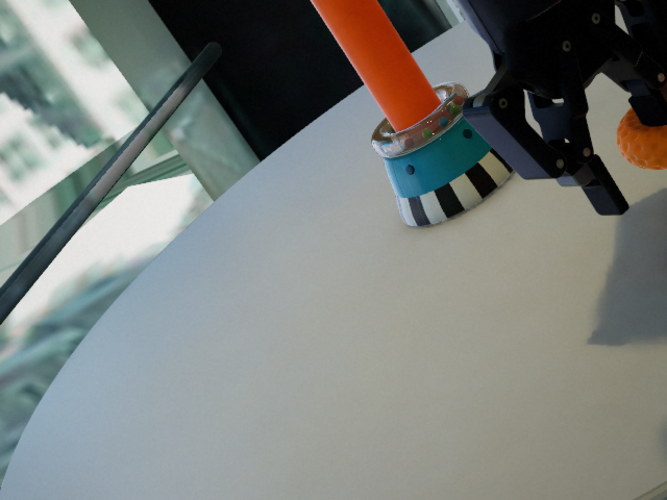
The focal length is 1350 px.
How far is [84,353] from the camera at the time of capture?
48.80 inches

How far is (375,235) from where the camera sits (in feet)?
3.49

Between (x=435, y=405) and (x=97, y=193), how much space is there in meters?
1.62

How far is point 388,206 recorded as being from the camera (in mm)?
1101

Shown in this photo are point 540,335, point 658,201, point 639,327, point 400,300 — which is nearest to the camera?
point 639,327

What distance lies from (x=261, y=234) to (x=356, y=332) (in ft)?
1.05

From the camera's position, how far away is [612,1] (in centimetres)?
72.8

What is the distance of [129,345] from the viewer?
118.6 centimetres

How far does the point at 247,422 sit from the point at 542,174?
12.00 inches

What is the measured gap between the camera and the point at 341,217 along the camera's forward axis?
114.6 centimetres

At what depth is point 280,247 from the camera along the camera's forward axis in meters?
1.17

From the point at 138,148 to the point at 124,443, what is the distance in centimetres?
152.7

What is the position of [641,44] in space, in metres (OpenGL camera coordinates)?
(0.174, 0.116, -0.763)

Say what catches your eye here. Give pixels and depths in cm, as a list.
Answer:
- toy (439, 167): 99.3 cm

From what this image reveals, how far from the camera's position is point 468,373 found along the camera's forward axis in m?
0.79

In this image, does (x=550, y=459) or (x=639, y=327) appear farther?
(x=639, y=327)

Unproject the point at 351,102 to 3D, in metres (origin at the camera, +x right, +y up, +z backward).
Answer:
(0.019, 0.155, -1.426)

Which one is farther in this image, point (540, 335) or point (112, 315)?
point (112, 315)
